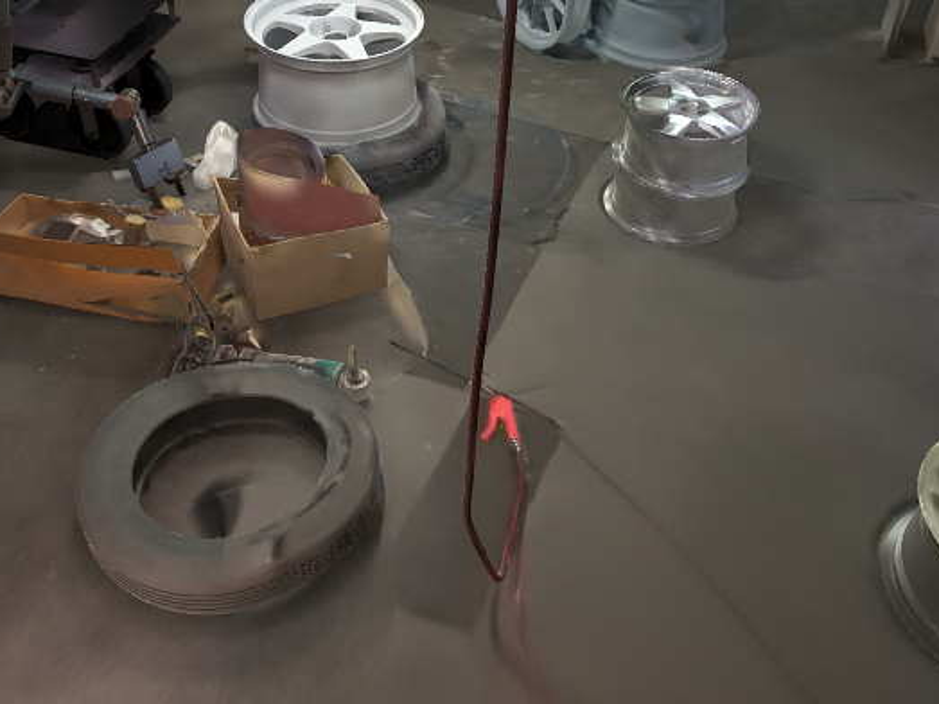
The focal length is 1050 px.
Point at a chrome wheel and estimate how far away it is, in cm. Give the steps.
Position in the image: (658, 158)
Edge pixels: (625, 128), (746, 136)
Size in the image = √((746 − 625)² + (136 − 128)²) = 121 px
Actual size ≈ 31.8 cm
Distance = focal length × actual size ÷ size in the image = 1050 × 31.8 ÷ 121 = 276.0 cm
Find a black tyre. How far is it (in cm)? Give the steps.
Position in the image: (351, 439)
Edge pixels: (84, 534), (376, 437)
Size in the image = √((376 − 84)² + (534 − 437)²) = 308 px
Actual size ≈ 58.3 cm
Distance = focal length × actual size ÷ size in the image = 1050 × 58.3 ÷ 308 = 198.8 cm
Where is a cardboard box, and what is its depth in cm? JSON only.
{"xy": [6, 261], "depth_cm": 251.6}
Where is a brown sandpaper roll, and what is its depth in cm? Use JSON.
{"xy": [273, 203], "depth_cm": 248.1}
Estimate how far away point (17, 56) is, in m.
2.821
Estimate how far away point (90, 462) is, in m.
2.057
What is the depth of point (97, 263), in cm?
244.2
